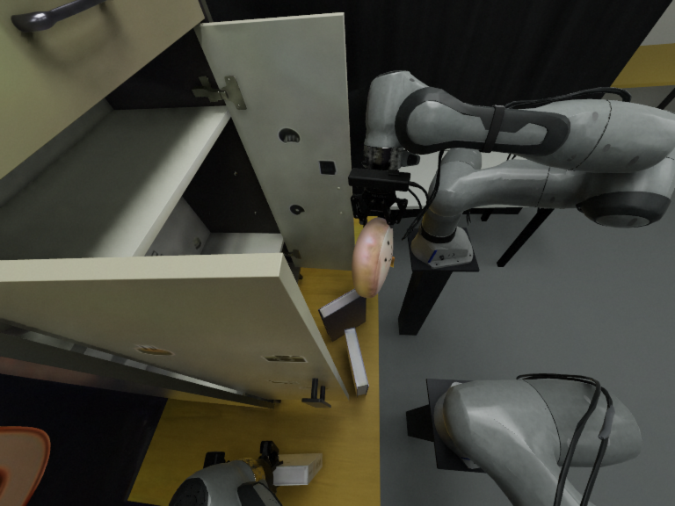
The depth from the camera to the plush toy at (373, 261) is 58.3 cm.
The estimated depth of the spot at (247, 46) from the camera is 43.7 cm.
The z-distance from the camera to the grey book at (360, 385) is 69.2 cm.
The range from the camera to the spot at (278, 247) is 88.0 cm.
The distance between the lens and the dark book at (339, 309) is 80.1 cm.
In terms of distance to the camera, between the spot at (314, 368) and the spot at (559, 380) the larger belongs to the spot at (559, 380).
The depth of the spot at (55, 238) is 35.6 cm.
